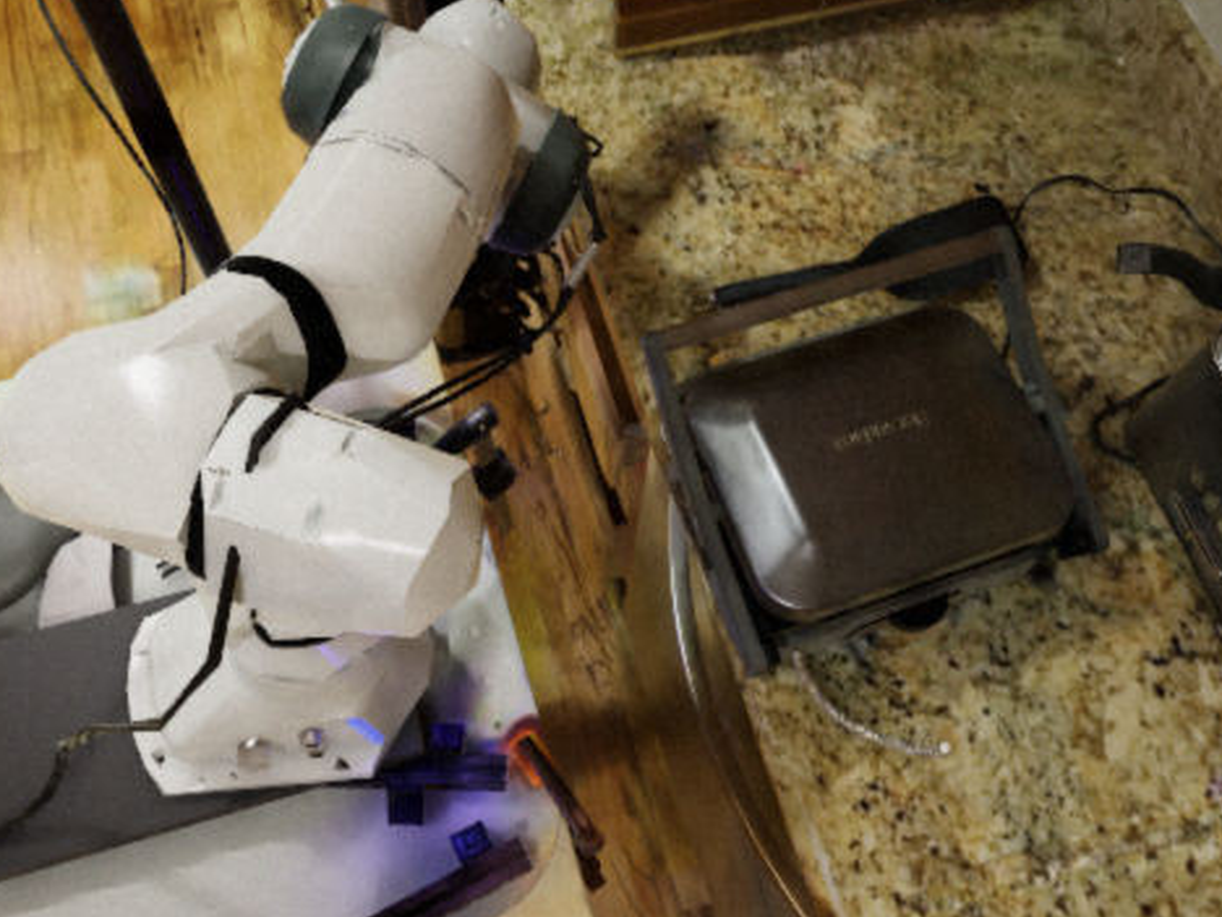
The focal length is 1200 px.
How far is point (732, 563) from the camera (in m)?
0.968
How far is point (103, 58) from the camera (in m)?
0.710
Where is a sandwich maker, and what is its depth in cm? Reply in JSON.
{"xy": [954, 508], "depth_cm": 94.6}
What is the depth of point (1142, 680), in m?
1.044
